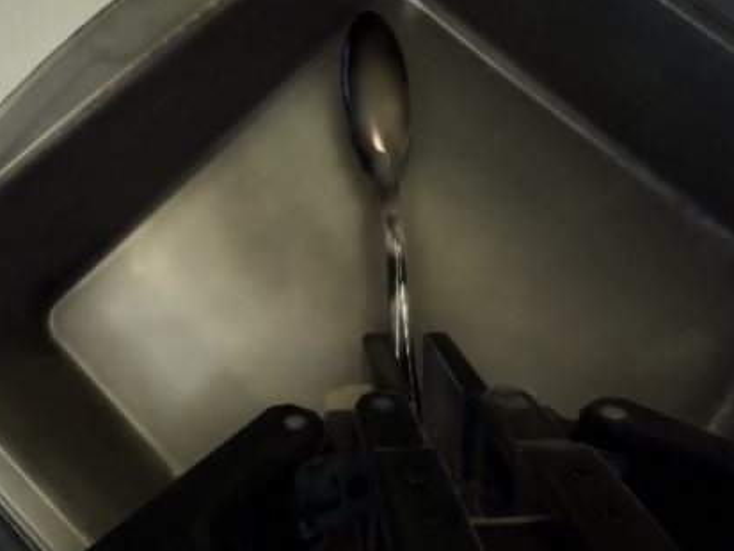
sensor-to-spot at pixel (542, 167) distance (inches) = 8
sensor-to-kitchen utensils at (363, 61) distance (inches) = 7
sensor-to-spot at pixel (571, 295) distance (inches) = 8
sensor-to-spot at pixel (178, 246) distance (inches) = 7
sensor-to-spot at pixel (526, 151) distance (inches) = 8
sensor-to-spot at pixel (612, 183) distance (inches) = 8
